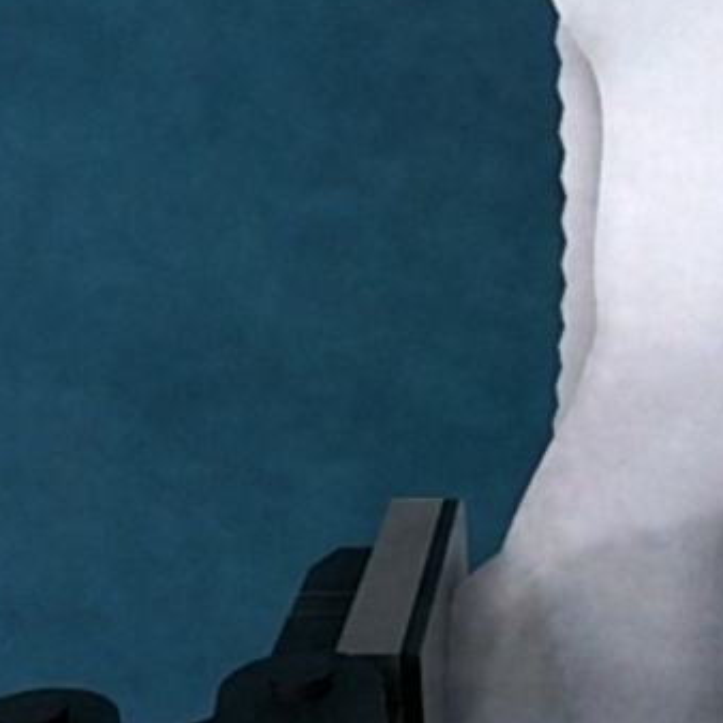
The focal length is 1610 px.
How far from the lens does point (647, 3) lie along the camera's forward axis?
0.450 ft

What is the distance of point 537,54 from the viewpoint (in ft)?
1.153

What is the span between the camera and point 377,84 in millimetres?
358

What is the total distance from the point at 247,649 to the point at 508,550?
0.857ft

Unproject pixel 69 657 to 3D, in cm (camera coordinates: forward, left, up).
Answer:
(40.7, 7.3, -7.4)

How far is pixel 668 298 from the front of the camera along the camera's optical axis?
0.472 feet

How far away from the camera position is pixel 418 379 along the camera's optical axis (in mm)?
375

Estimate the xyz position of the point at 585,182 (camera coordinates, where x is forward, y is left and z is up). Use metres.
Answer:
(0.156, -0.022, 0.017)

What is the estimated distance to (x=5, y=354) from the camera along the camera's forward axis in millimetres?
387

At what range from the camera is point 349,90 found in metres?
0.359

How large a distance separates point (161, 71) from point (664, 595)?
244 millimetres

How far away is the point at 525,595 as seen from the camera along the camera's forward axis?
0.471 ft

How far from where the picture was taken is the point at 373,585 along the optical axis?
13.5 cm

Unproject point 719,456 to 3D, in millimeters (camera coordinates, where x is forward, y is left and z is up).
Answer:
(147, -33, -9)
